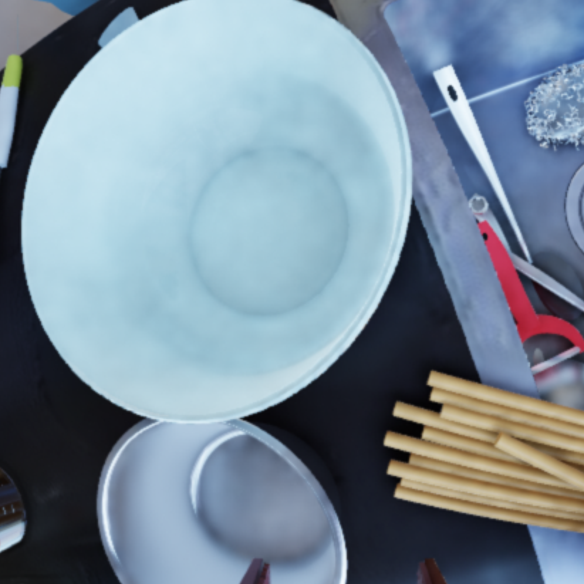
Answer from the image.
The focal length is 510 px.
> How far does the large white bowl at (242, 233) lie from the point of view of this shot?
0.287 metres
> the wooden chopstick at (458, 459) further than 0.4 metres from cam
nope
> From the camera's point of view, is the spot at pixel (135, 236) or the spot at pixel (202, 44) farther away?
the spot at pixel (135, 236)
